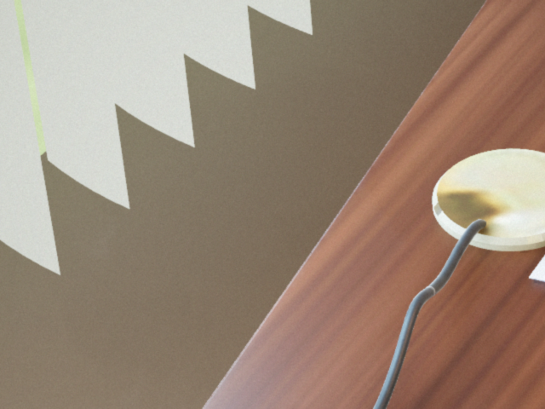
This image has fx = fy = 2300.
What's the straight distance from the dark grey cable at (382, 400) over to the pale yellow disc at (489, 181)?
A: 0.15 m
B: 0.04 m
C: 0.08 m
Answer:
A: 0.15 m
In terms of distance to the camera, which is greater: the dark grey cable at (382, 400) or point (421, 152)?
A: the dark grey cable at (382, 400)
B: point (421, 152)
Answer:
B: point (421, 152)
Estimate how far point (467, 102) lies from point (421, 152) in the physical scene.
A: 0.04 m
B: 0.02 m
Answer:
A: 0.04 m
Let me know the depth of the pale yellow disc at (489, 181).
A: 1.52 m
B: 0.97 m
Answer:
B: 0.97 m
Depth of point (467, 102) from the viewer?
A: 1.77 m
B: 0.59 m
C: 1.03 m
Answer:
C: 1.03 m
Can you tell how far point (484, 183) is from the camera?
A: 0.97 m
B: 0.55 m
Answer:
A: 0.97 m
